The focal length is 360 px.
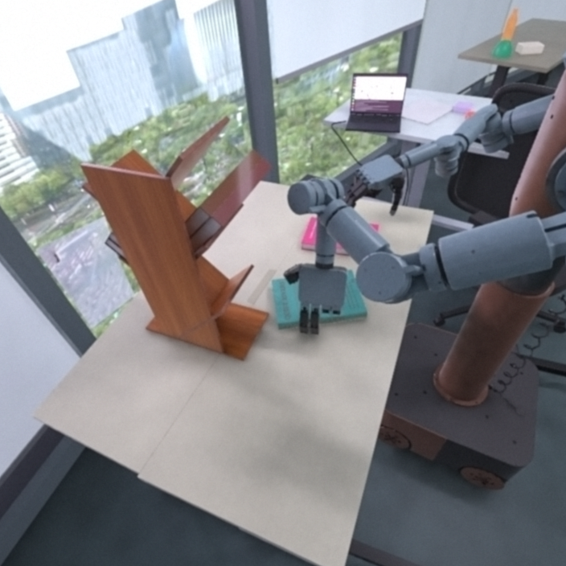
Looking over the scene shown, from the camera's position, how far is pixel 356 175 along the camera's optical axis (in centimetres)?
112.6

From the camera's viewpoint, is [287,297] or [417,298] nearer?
[287,297]

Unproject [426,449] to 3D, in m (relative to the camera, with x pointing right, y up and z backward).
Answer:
(0.549, -0.638, -1.382)

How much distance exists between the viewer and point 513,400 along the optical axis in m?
1.341

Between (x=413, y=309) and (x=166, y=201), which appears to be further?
(x=413, y=309)

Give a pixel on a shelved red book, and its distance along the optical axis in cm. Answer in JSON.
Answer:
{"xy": [254, 174], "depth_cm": 75.7}

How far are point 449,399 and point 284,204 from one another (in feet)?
3.152

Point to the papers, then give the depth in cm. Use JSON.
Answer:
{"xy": [428, 108], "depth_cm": 197.8}

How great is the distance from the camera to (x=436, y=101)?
2.057 m

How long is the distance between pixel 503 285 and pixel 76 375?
44.71 inches

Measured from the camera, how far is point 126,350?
96.8cm

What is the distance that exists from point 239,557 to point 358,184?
4.422 feet

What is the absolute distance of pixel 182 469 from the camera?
74.7 centimetres

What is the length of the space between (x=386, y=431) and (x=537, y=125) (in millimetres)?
1163

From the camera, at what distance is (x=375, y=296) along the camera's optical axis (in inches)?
21.18

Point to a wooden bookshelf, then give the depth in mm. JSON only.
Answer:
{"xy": [156, 230], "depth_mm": 687}

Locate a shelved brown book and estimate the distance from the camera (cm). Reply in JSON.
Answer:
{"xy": [224, 190], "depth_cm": 69.1}

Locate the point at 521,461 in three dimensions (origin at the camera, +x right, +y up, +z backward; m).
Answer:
(0.789, -0.589, -1.195)

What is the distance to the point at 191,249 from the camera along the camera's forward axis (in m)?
0.694

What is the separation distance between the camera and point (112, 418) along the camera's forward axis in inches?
32.90

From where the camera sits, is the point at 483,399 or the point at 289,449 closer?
the point at 289,449

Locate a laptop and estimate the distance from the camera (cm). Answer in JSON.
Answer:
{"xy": [385, 87], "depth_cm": 187.5}
